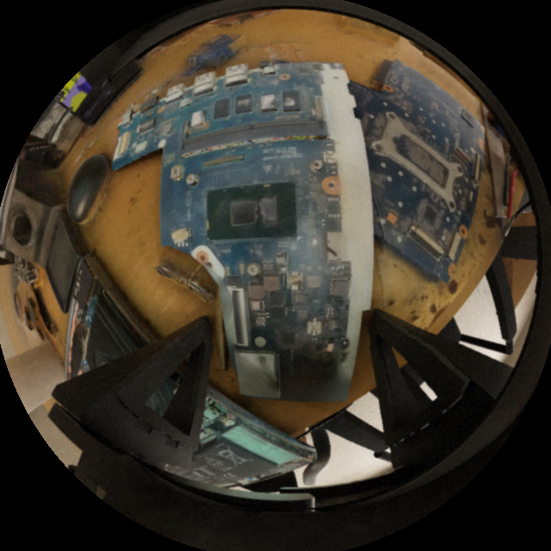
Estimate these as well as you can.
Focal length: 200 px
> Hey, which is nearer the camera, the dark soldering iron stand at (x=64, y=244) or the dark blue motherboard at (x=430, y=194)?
the dark blue motherboard
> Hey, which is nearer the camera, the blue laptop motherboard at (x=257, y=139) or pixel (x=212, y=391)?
the blue laptop motherboard at (x=257, y=139)
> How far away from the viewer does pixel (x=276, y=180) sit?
approx. 81mm
